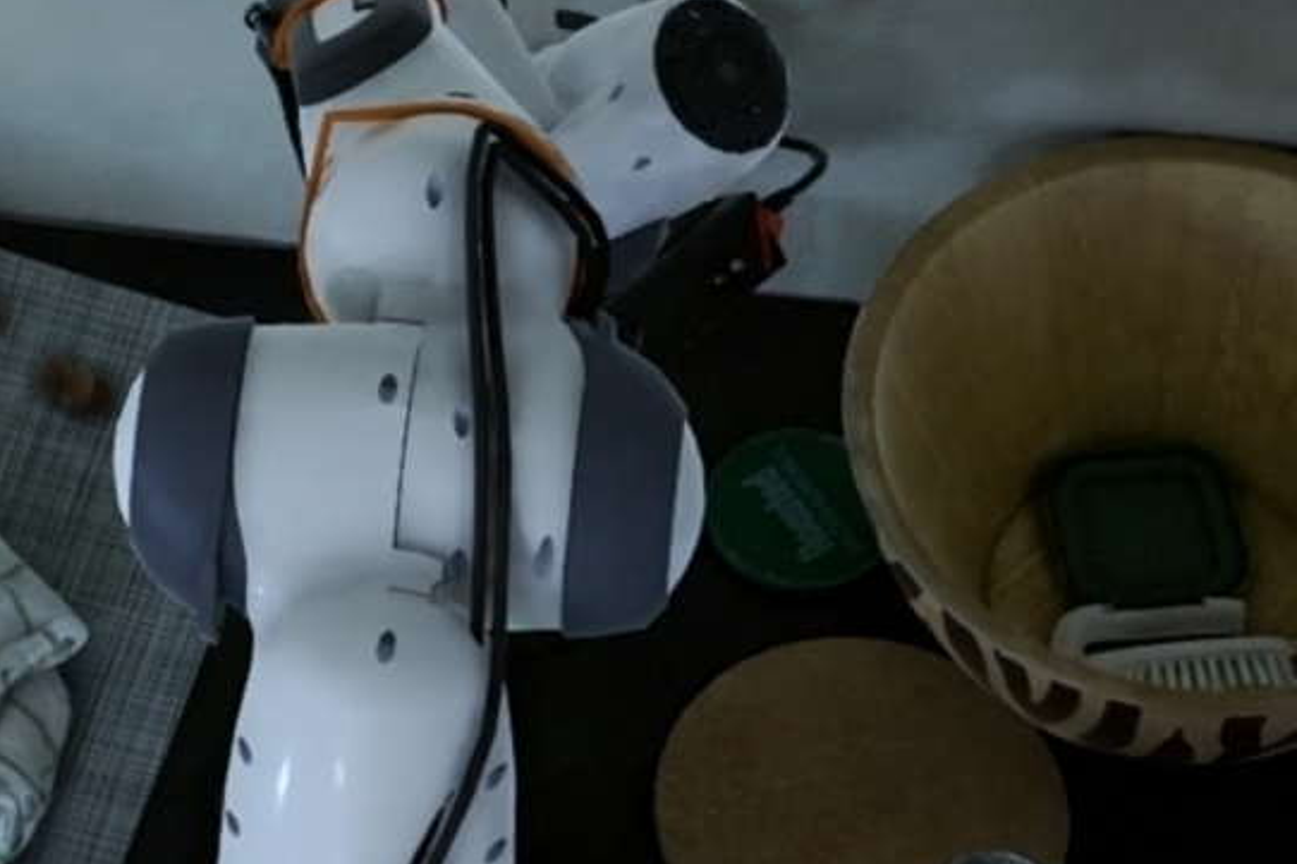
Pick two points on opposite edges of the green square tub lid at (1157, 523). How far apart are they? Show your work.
True span ≈ 8.8 cm
Edge pixels: (1050, 534), (1239, 515)
Apparent span = √((1239 - 1050)² + (534 - 515)²) = 190 px
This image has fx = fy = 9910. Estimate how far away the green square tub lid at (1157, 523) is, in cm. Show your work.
Depth = focal length × true span / apparent span = 9910 × 8.8 / 190 = 459.0 cm
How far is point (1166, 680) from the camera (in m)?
4.38
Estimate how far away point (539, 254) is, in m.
3.74
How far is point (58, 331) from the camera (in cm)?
450.9
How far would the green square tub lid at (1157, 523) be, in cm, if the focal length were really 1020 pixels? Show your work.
Depth = focal length × true span / apparent span = 1020 × 8.8 / 190 = 47.2 cm
